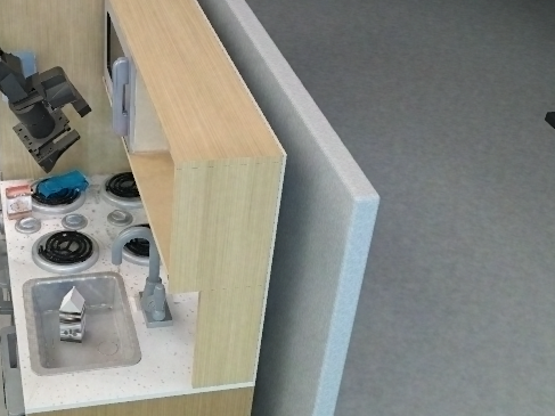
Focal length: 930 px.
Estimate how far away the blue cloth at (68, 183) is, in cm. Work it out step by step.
Real size ≈ 9.7 cm
Endpoints: (42, 192), (85, 179)
Size in pixels = √((85 - 42)² + (192 - 179)²) = 45 px
Distance = focal length · real size / size in pixels = 930 · 9.7 / 45 = 200.5 cm
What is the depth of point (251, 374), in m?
1.579
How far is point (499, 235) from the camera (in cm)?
305.7
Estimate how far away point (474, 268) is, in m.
2.903
